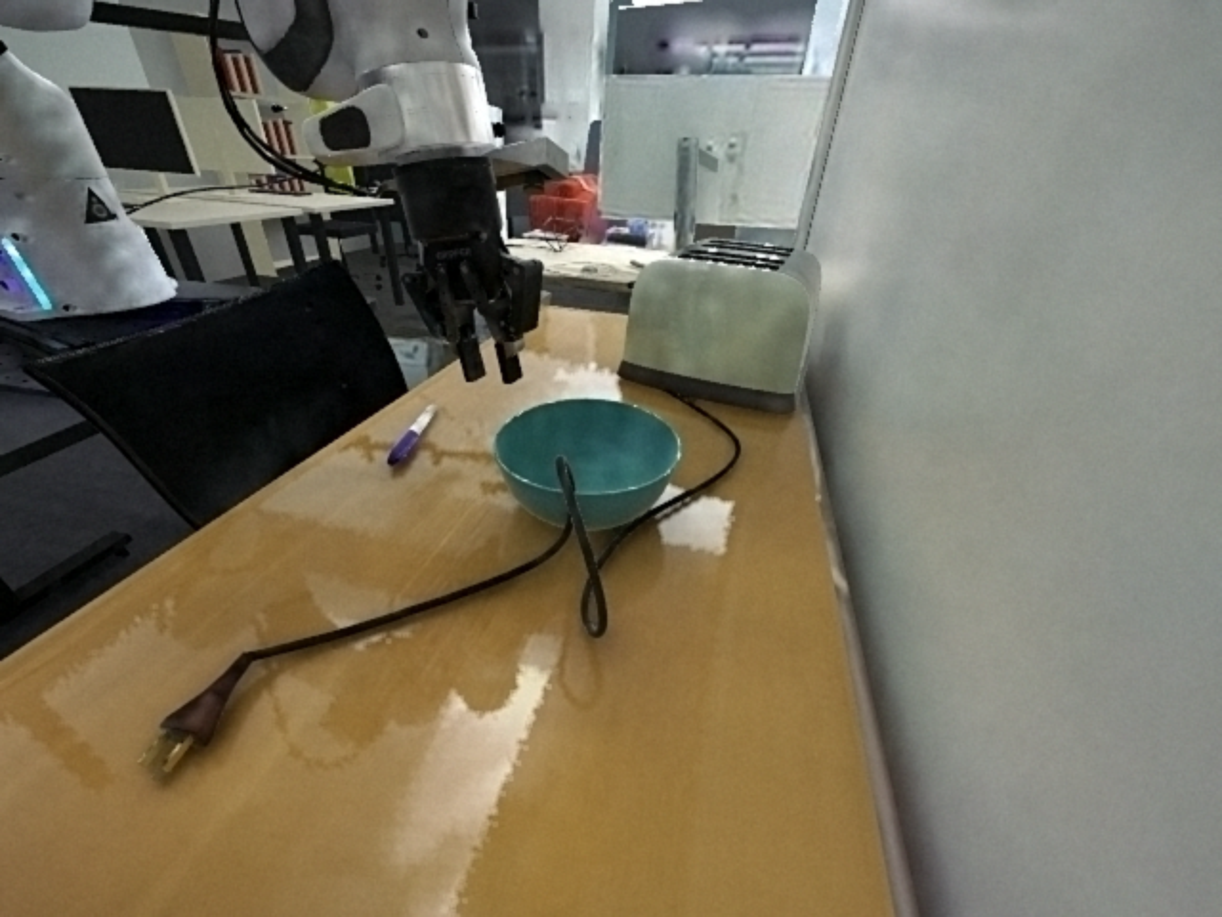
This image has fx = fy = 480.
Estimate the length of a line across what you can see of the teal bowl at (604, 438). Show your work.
Actual span ≈ 16.1 cm
Edges: (494, 456), (673, 471)
Apparent span = √((673 - 494)² + (471 - 456)²) = 180 px
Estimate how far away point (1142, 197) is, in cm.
20.8
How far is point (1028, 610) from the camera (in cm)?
23.3
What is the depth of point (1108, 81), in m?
0.242
